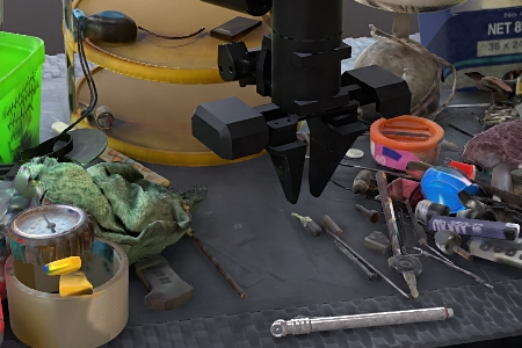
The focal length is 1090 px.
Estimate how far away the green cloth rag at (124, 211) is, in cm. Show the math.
Physical size ~ 13.8 cm
Endpoints: (16, 178), (186, 231)
Size in the image = sqrt((186 - 16)**2 + (231 - 178)**2) = 178 px
Depth = focal length * physical size / size in the image = 1090 * 13.8 / 178 = 84.5 cm
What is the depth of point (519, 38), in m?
1.202
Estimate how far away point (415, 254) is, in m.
0.911
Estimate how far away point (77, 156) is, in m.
0.929
